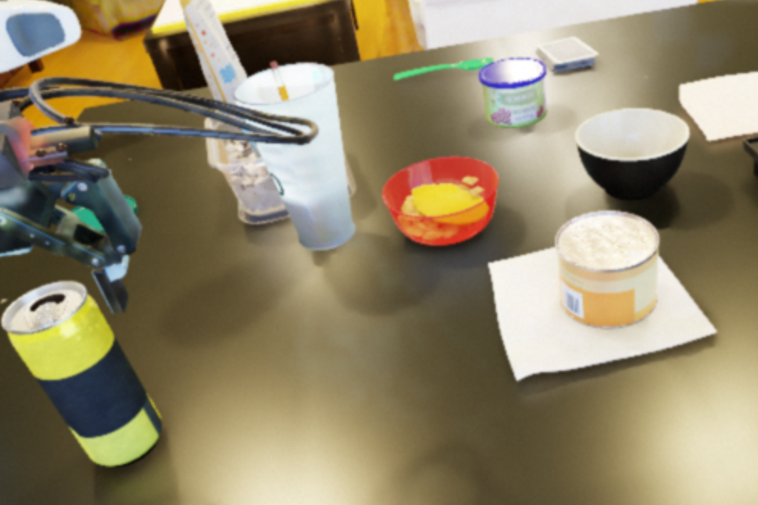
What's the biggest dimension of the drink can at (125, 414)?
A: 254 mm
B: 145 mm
B
